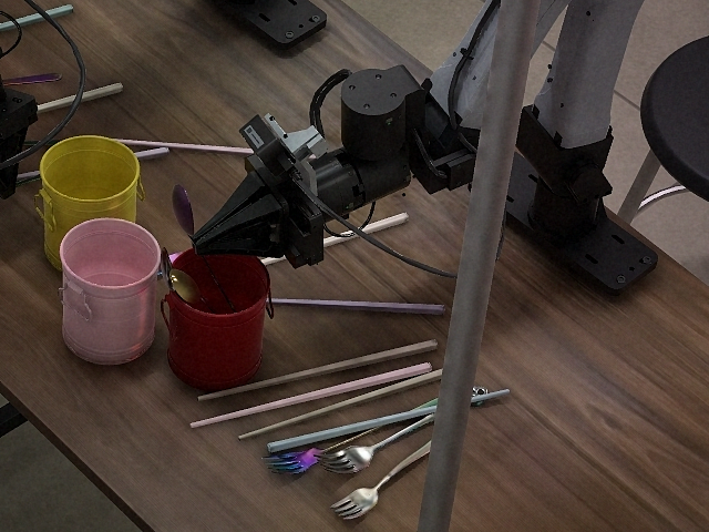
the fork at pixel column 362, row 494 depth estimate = 2.29 metres.
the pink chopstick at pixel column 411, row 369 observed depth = 2.38 metres.
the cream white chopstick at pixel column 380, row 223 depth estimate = 2.51 metres.
